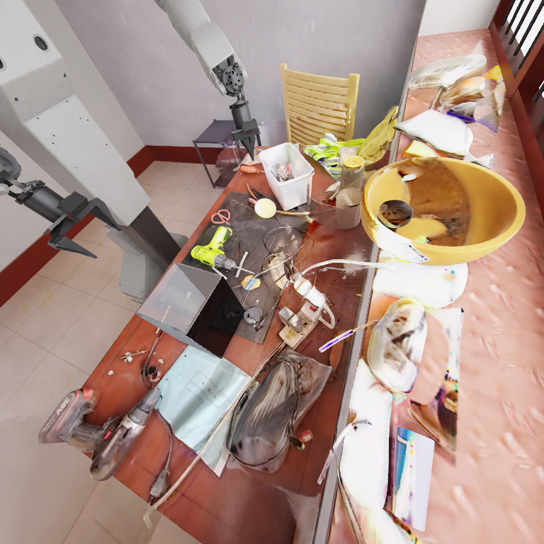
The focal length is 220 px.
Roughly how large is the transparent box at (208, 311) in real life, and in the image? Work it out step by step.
True size ≈ 24.1 cm
Opposite edges: (155, 285), (237, 326)
Size in the image = sqrt((237 - 155)^2 + (326 - 285)^2) = 92 px
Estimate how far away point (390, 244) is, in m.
0.40
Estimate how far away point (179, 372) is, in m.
0.61
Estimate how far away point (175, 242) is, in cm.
117.9
